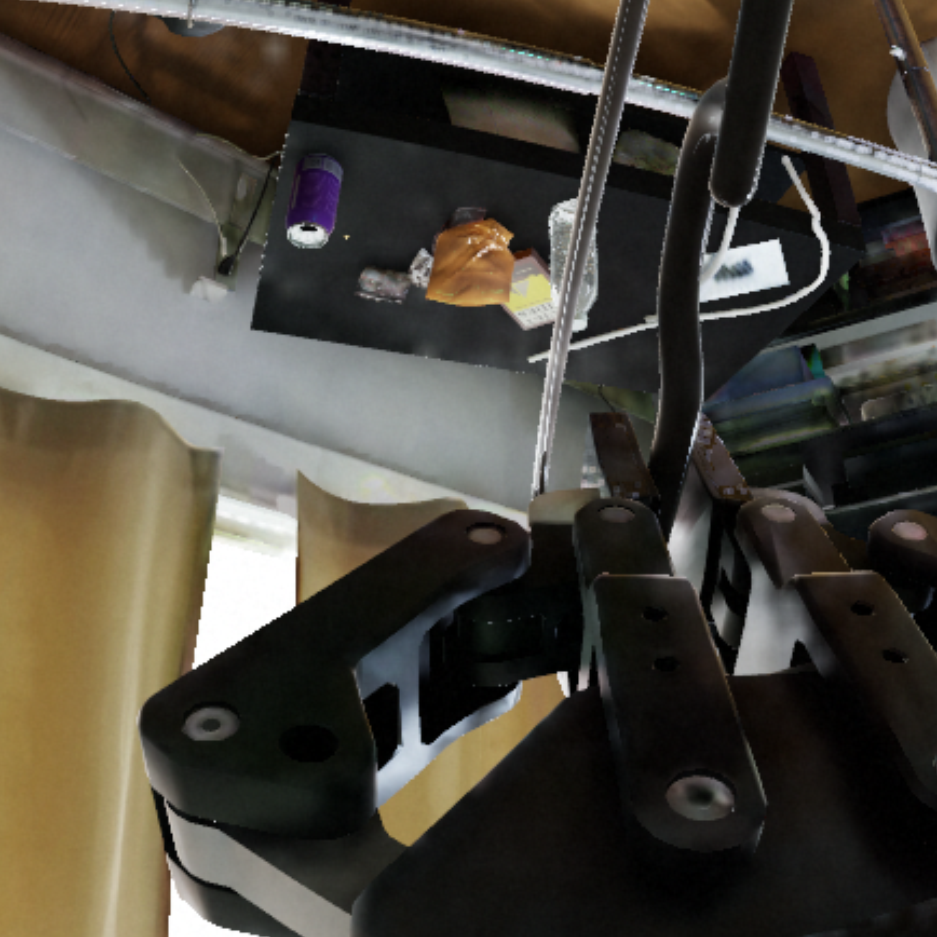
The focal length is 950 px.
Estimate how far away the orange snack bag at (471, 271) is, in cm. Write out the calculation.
Actual size ≈ 12.6 cm
Opposite edges: (466, 306), (480, 220)
Size in pixels = √((480 − 466)² + (306 − 220)²) = 87 px
Depth = focal length × actual size ÷ size in pixels = 950 × 12.6 ÷ 87 = 137.6 cm
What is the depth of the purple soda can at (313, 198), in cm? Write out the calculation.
Actual size ≈ 13.0 cm
Opposite edges: (305, 248), (321, 153)
Size in pixels = √((321 − 305)² + (248 − 153)²) = 96 px
Depth = focal length × actual size ÷ size in pixels = 950 × 13.0 ÷ 96 = 128.6 cm
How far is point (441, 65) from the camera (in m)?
1.409
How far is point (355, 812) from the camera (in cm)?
8.1
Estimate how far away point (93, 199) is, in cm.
162.0
